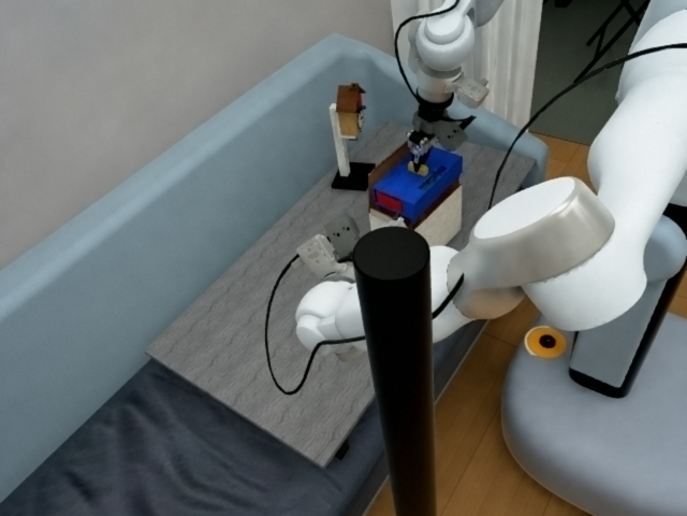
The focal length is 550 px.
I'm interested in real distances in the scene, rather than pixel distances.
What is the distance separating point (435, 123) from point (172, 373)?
831 mm

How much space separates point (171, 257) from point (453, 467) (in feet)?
3.10

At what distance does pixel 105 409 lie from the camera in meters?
1.29

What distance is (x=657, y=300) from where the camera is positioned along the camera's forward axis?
1.01 meters

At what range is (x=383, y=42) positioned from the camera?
2.18 meters

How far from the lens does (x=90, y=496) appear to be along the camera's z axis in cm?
110.4

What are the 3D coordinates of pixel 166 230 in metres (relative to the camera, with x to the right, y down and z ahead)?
(-0.426, -0.066, 1.322)

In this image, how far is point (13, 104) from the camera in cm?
114.8

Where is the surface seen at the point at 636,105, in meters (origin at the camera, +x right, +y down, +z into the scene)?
(0.287, -0.149, 0.538)

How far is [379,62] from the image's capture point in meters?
1.67

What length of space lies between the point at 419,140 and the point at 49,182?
2.809 feet

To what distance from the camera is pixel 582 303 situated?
0.43 metres

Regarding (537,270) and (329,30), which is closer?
(537,270)

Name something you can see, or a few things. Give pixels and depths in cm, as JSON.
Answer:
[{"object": "blue box", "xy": [419, 199], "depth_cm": 109.6}, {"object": "clock stand", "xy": [352, 175], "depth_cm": 153.2}, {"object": "tripod", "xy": [396, 354], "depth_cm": 21.5}]

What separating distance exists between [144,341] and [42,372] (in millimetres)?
243

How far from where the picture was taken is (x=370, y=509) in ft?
4.81

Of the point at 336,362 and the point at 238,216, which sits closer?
the point at 336,362

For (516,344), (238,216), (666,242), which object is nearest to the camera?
(666,242)
